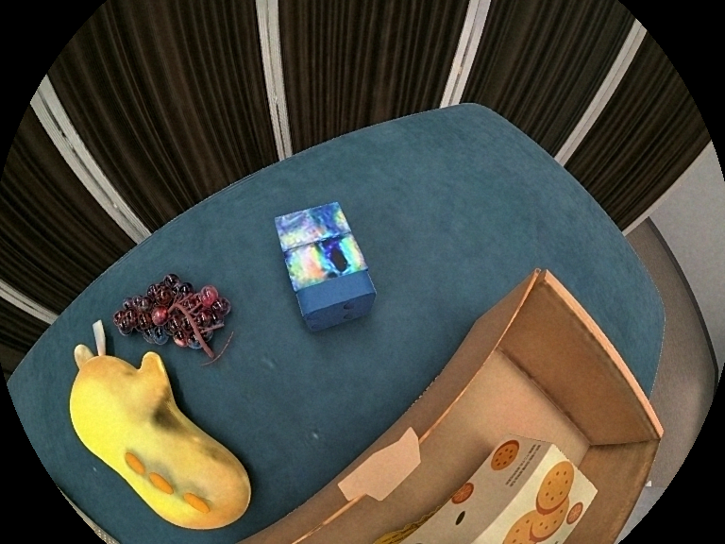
**How long does the blue box near 327,255 measure from end to end? Answer in centimetres. Leave out the unit.**
10.8

**Does the blue box near 327,255 fit in 3 cm of space side to side?**
No.

**Camera-to-yellow plush toy near 143,408 range? Answer in centimetres. Leave out the unit.**
12.7

**Compute the depth of the blue box near 327,255 in camera coordinates. Answer in centimetres. Leave out the unit.**
20.4

